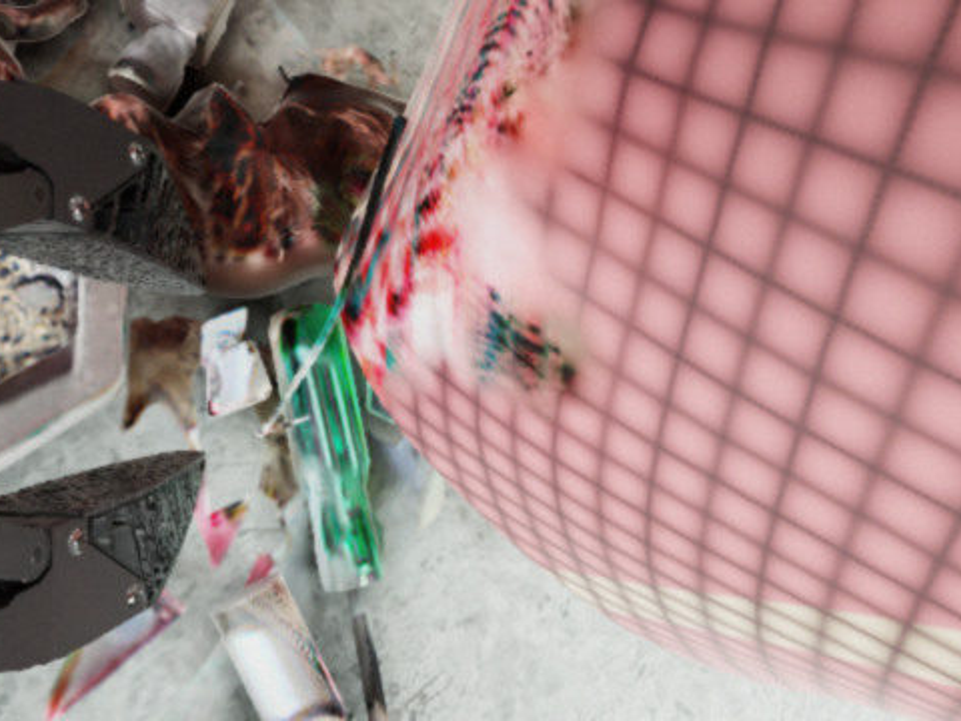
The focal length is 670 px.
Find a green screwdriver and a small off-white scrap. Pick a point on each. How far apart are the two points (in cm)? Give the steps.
Green screwdriver: pixel (317, 453), depth: about 22.9 cm
Small off-white scrap: pixel (239, 375), depth: about 22.9 cm
Difference across the image: about 3.8 cm
Depth difference = 22.9 - 22.9 = 0.0 cm
Straight-line distance = sqrt(difference across the image^2 + depth difference^2) = sqrt(3.8^2 + 0.0^2) = 3.8 cm
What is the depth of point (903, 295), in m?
0.07
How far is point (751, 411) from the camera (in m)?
0.09
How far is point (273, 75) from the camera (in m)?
0.27
